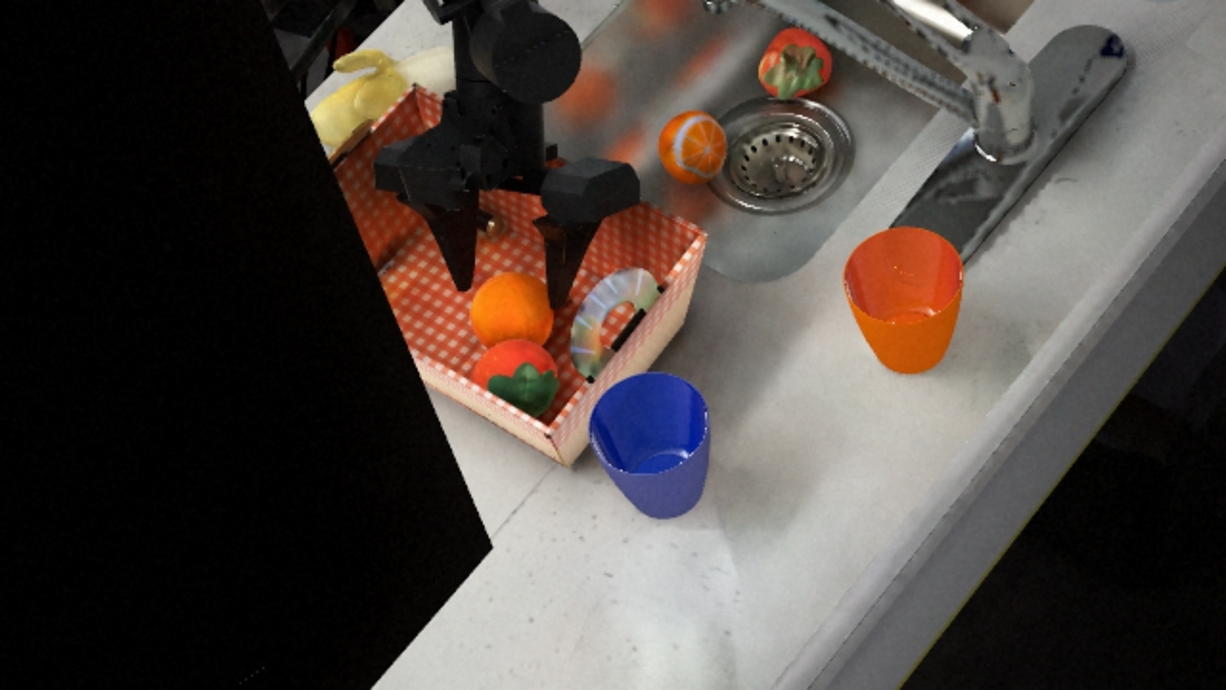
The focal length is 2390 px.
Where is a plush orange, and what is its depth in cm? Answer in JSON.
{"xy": [495, 319], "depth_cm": 160.8}
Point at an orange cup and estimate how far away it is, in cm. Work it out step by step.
Pixel: (889, 292)
Edge pixels: (903, 228), (903, 373)
Size in pixels = 373 - 228 = 145 px
Physical size ~ 9.7 cm
Depth = focal length * physical size / size in pixels = 2390 * 9.7 / 145 = 159.9 cm
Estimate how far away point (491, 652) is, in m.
1.528
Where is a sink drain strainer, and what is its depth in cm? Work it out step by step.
Pixel: (772, 173)
Edge pixels: (728, 171), (827, 151)
Size in pixels = sqrt((827 - 728)**2 + (171 - 151)**2) = 101 px
Physical size ~ 8.0 cm
Depth = focal length * physical size / size in pixels = 2390 * 8.0 / 101 = 189.3 cm
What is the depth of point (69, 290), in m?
0.710
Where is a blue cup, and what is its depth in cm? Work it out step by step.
Pixel: (646, 428)
Edge pixels: (649, 371), (649, 515)
Size in pixels = 515 - 371 = 144 px
Physical size ~ 9.4 cm
Depth = focal length * physical size / size in pixels = 2390 * 9.4 / 144 = 156.0 cm
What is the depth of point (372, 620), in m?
0.942
